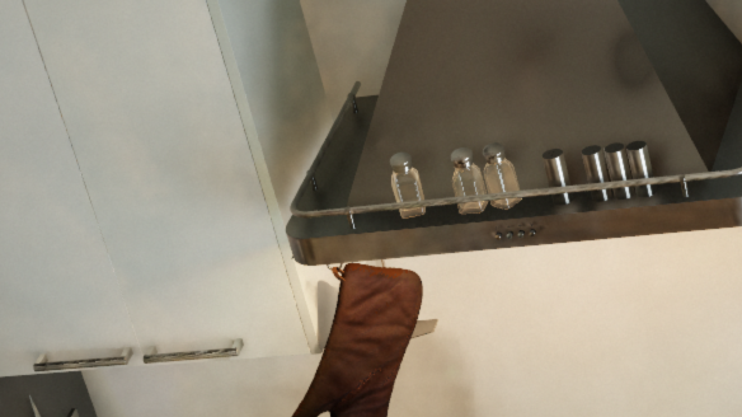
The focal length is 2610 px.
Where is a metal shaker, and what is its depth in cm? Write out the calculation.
Pixel: (639, 167)
Edge pixels: (635, 141), (643, 177)
Size in the image = sqrt((643 - 635)^2 + (177 - 141)^2) = 37 px
True size: about 5.6 cm
Depth = focal length * true size / size in the image = 2610 * 5.6 / 37 = 395.0 cm
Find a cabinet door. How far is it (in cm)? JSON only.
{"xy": [173, 79], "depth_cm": 411.5}
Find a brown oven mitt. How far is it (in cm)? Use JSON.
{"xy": [381, 336], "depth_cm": 429.8}
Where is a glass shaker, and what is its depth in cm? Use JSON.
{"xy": [402, 168], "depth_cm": 397.1}
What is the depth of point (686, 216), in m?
3.866
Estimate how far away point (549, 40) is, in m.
3.977
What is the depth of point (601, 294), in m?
4.542
